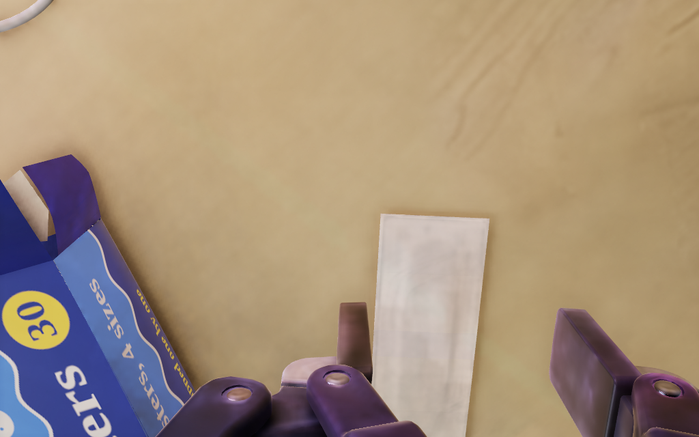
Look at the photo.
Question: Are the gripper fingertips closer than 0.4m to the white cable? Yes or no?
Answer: yes

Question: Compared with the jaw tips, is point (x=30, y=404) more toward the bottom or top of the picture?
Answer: bottom

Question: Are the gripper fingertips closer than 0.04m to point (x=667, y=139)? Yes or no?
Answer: no

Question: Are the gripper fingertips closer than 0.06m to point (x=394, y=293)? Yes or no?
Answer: yes

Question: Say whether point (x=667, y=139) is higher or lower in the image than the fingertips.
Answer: higher

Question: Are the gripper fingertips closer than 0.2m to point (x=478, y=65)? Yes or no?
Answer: yes

